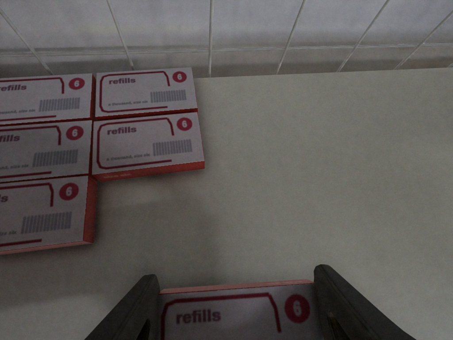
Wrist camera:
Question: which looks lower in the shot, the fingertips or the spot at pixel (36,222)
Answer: the fingertips

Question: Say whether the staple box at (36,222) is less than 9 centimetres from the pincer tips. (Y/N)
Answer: N

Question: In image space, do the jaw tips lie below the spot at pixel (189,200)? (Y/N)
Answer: Y

